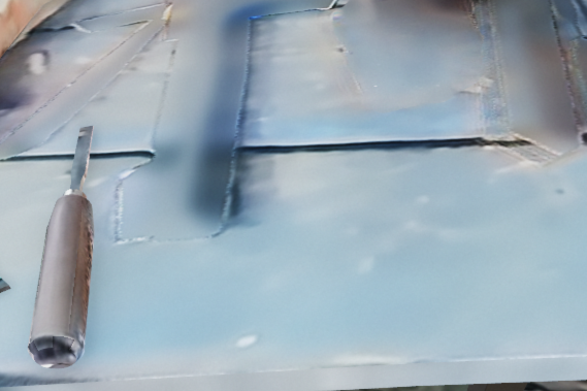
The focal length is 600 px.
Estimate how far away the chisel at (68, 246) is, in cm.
40.0
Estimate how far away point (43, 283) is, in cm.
39.3
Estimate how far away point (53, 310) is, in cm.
37.6
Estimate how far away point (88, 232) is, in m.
0.430
